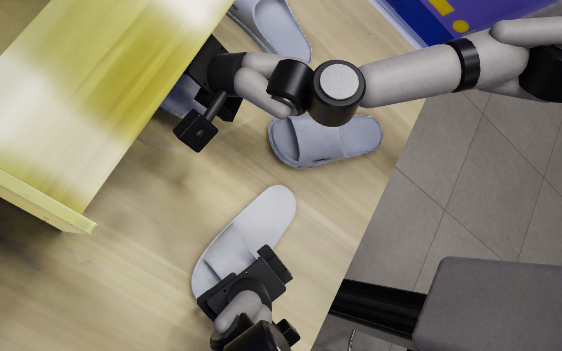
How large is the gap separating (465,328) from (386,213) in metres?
1.315

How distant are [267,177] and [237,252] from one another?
161 mm

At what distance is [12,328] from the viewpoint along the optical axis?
61.4cm

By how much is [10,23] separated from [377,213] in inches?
61.35

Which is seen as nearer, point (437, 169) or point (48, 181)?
point (48, 181)

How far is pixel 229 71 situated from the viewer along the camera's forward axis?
1.786 feet

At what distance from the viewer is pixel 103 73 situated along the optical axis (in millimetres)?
480

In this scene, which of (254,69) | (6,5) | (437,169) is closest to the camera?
(254,69)

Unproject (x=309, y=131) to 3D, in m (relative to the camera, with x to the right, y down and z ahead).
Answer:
(0.053, -0.083, 0.826)

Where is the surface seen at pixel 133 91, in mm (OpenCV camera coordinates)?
(-167, -95, 494)

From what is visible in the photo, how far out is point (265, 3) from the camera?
0.846 meters

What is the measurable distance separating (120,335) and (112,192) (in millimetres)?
224

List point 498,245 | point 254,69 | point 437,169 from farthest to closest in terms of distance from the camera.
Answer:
point 498,245 > point 437,169 > point 254,69

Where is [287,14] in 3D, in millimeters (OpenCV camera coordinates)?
(12, -314, 855)

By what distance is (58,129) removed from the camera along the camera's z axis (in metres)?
0.454

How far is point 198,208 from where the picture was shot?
0.758 metres

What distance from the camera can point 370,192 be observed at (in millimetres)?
944

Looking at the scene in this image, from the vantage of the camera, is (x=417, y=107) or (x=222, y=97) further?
(x=417, y=107)

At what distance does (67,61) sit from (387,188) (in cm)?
165.5

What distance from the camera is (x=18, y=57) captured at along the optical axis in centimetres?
44.3

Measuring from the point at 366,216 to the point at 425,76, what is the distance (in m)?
0.468

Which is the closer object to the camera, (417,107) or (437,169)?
(417,107)

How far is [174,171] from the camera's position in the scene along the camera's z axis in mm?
744
